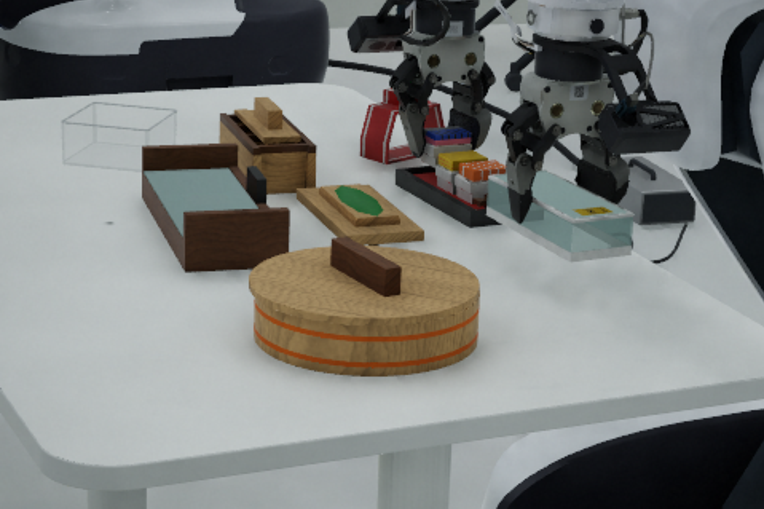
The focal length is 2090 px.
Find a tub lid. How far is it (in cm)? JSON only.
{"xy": [421, 284], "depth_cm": 159.0}
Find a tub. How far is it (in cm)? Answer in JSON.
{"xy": [271, 335], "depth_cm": 155.1}
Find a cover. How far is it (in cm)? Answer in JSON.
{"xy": [560, 230], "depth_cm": 169.5}
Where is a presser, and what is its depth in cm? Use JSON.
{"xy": [268, 115], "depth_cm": 198.9}
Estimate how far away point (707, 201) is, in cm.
214.9
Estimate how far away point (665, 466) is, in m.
2.284
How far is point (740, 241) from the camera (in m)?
2.182
